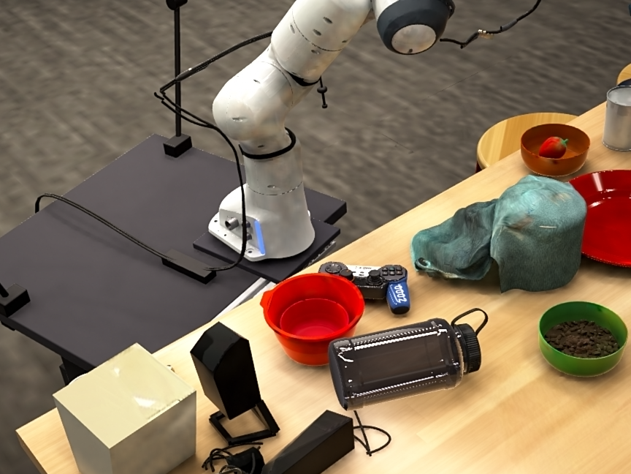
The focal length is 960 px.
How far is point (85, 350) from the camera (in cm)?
178.6
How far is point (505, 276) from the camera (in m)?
1.458
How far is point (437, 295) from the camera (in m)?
1.494
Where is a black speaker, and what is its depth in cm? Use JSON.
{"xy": [228, 379], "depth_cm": 123.5}
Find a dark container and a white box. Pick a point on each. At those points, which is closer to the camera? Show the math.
Dark container: at (352, 361), depth ≈ 126.9 cm
White box: at (118, 445), depth ≈ 113.4 cm
Compare the depths: 113.4 < 126.9
Closer: white box
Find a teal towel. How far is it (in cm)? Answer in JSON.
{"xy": [548, 205], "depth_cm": 141.4}
